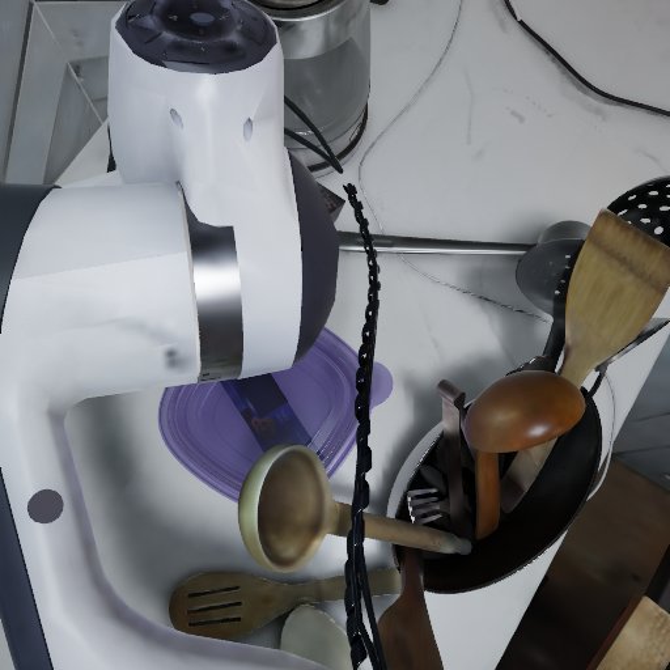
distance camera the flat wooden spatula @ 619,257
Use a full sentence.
Seen from the camera, the flat wooden spatula @ 619,257 lies at a depth of 413 mm.
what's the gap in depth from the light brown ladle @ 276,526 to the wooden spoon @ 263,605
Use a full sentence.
The depth of the wooden spoon @ 263,605 exceeds that of the light brown ladle @ 276,526 by 238 mm.
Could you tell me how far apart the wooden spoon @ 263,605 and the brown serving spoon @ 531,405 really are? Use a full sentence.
The actual distance between the wooden spoon @ 263,605 and the brown serving spoon @ 531,405 is close to 350 mm.
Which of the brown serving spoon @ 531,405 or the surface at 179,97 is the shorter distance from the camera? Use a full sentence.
Of the two, the brown serving spoon @ 531,405 and the surface at 179,97, the one nearest the camera is the surface at 179,97.
